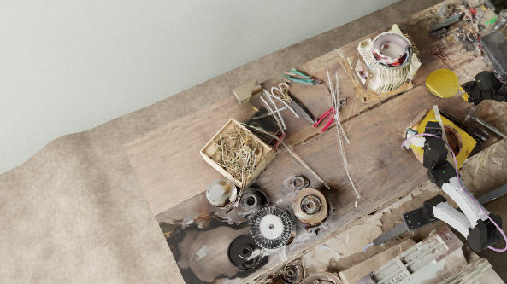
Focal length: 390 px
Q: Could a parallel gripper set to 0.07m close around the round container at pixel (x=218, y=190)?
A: nope
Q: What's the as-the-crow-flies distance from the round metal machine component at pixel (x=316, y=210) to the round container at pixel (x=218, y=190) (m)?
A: My estimate is 0.40m.
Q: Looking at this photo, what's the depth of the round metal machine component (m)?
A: Looks like 1.52m.
